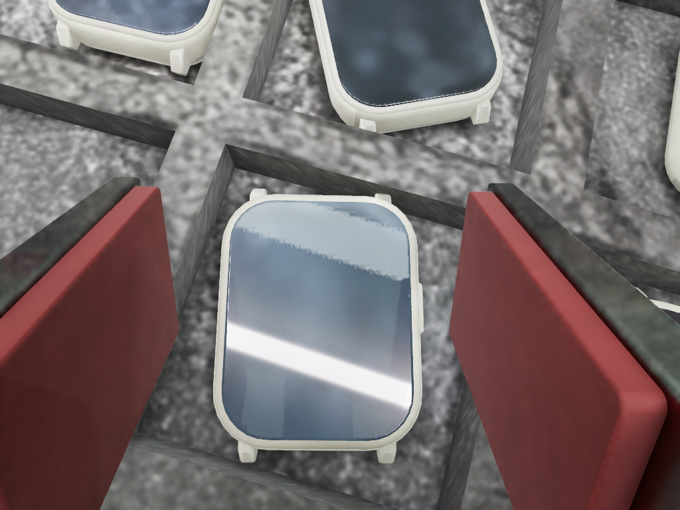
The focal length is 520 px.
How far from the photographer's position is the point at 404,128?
11.4cm

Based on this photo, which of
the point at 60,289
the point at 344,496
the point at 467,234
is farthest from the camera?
the point at 344,496

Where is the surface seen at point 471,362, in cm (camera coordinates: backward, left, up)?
(-6.8, -1.7, -1.4)

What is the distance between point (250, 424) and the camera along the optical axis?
9.1 cm

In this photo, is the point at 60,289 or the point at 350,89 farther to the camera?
the point at 350,89

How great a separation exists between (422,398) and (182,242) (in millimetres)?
56

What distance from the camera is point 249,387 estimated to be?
0.092m

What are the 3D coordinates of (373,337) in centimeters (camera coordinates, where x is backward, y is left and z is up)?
(-9.5, -0.6, -1.5)

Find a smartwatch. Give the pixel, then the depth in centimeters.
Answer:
(351, 338), 9.5 centimeters

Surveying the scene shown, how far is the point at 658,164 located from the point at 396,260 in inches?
2.72

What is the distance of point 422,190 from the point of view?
102mm

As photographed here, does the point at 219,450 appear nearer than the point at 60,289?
No

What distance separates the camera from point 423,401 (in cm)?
10.5

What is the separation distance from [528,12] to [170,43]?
0.085m

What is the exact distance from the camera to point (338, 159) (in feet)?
0.337

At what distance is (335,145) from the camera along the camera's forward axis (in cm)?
10.3

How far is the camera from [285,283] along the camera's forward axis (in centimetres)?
9.7

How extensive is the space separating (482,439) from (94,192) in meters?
0.073
